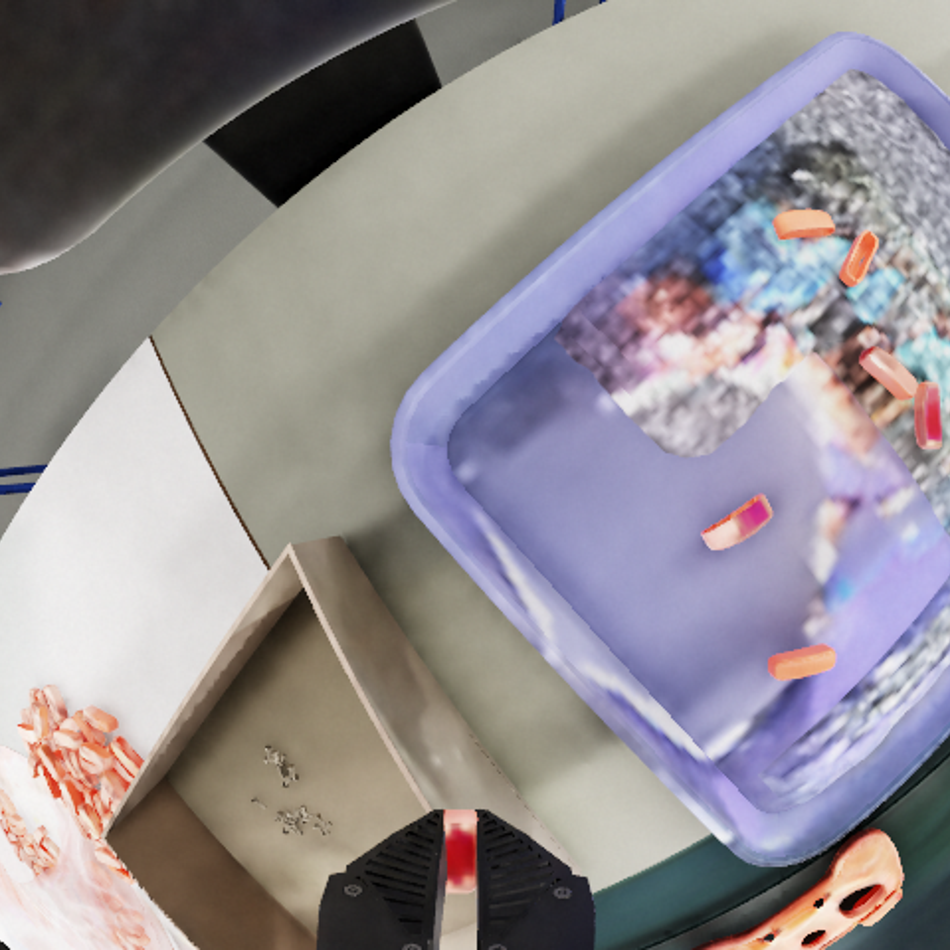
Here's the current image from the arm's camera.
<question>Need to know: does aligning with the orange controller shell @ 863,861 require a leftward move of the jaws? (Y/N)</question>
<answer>N.</answer>
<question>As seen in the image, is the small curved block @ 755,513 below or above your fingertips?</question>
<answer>Above.</answer>
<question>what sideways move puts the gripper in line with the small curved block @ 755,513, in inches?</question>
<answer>4.9 inches right.</answer>
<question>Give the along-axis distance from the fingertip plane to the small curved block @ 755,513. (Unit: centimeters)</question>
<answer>About 4.3 centimeters.</answer>
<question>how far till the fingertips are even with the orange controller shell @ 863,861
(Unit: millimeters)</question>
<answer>About 36 millimeters.</answer>
